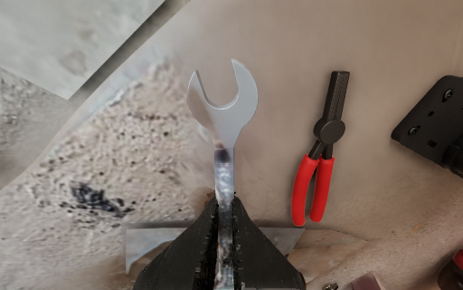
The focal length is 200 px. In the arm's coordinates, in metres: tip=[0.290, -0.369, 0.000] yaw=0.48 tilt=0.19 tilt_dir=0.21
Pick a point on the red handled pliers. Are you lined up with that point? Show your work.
Red handled pliers: at (333, 104)
Spot straight below the gripper: (217, 162)
Gap right in the picture: about 0.093 m
Gap up in the picture: about 0.053 m
Picture right, in the arm's axes = (cos(yaw), sin(yaw)) = (cos(0.48), sin(0.48)) = (0.887, 0.462)
Picture up, in the arm's axes = (-sin(yaw), cos(yaw)) = (-0.462, 0.887)
Move = gap right * picture right + gap up * picture up = 0.093 * (0.887, 0.462) + 0.053 * (-0.462, 0.887) = (0.058, 0.090) m
New position = tip + move = (0.290, -0.369) + (0.058, 0.090) = (0.348, -0.279) m
Length of the move = sqrt(0.058^2 + 0.090^2) = 0.107 m
Lined up (within 0.02 m)? 0.107 >= 0.02, so no
